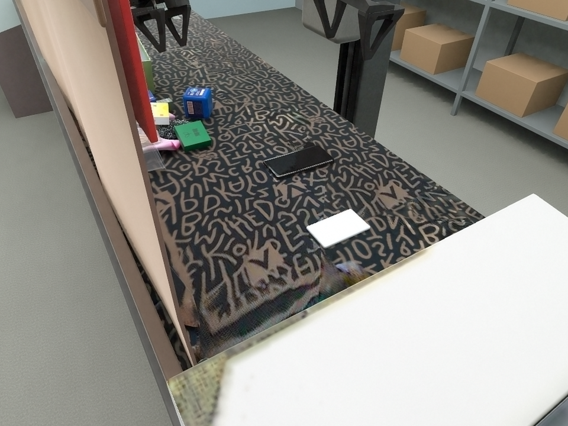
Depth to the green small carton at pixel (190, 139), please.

839 mm.

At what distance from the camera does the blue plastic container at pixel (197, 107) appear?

926 mm.

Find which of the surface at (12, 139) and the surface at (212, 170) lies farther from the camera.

The surface at (12, 139).

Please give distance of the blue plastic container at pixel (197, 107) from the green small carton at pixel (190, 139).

123 mm.

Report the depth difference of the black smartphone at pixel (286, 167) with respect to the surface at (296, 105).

-221 mm.

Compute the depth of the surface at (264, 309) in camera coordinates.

556 mm.

